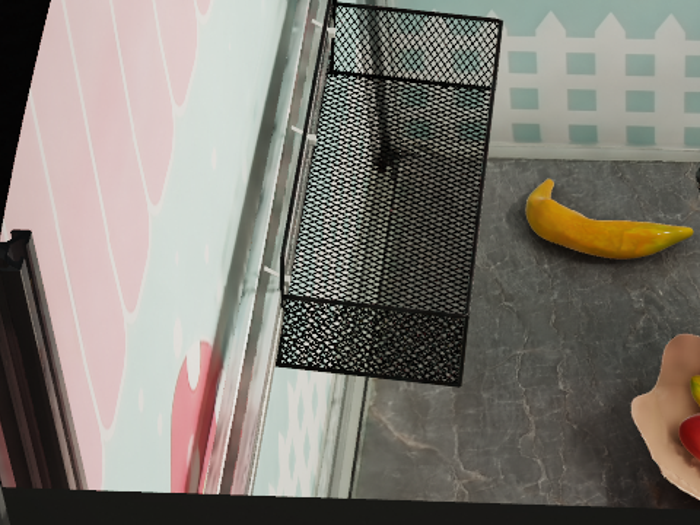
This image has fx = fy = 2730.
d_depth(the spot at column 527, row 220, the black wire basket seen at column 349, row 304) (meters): 0.7
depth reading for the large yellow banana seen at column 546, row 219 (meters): 2.7
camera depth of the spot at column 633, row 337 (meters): 2.7
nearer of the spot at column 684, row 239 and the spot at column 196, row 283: spot at column 196, row 283
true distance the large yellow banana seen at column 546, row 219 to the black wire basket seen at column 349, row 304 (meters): 0.7
